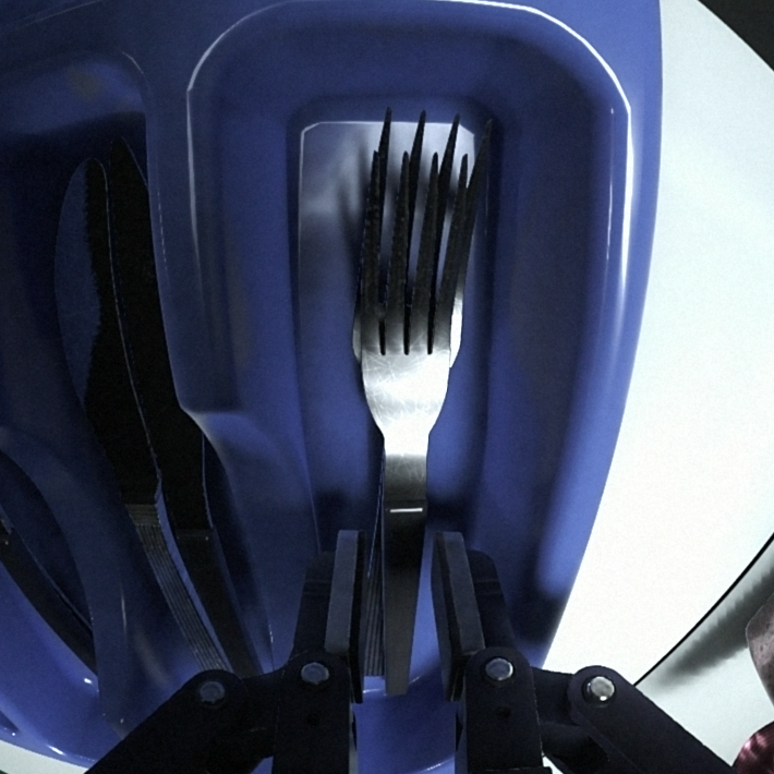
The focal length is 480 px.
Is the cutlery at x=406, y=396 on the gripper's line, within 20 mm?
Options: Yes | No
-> No
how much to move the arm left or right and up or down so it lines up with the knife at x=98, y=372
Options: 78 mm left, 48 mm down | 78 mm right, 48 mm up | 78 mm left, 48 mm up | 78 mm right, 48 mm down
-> 78 mm left, 48 mm up
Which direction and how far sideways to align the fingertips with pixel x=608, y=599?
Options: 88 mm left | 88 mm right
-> 88 mm right
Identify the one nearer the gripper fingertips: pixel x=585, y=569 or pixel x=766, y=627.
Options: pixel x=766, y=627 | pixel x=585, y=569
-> pixel x=585, y=569
